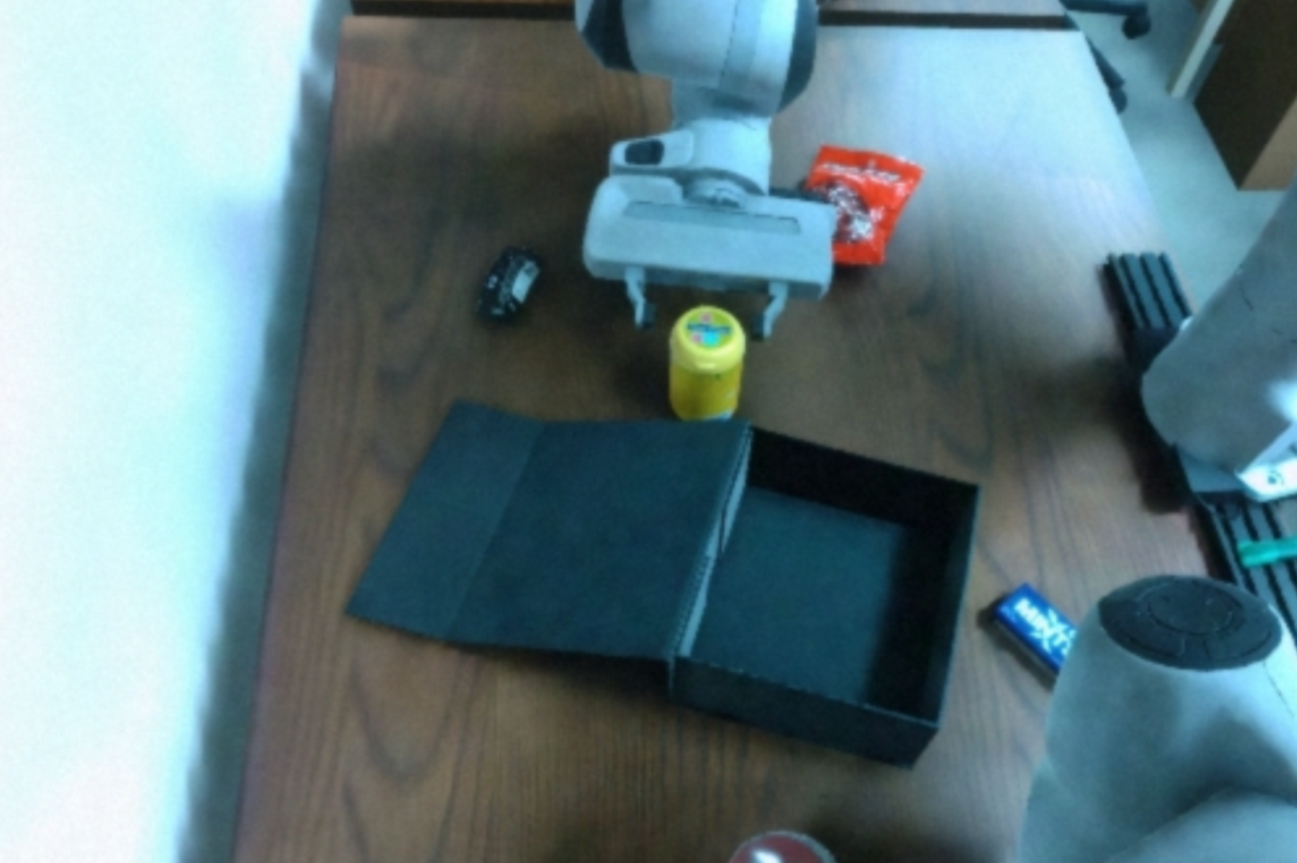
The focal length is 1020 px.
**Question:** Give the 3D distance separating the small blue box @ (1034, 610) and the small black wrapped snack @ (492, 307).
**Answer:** Just about 51.7 cm.

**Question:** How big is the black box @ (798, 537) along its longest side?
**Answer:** Approximately 43.3 cm.

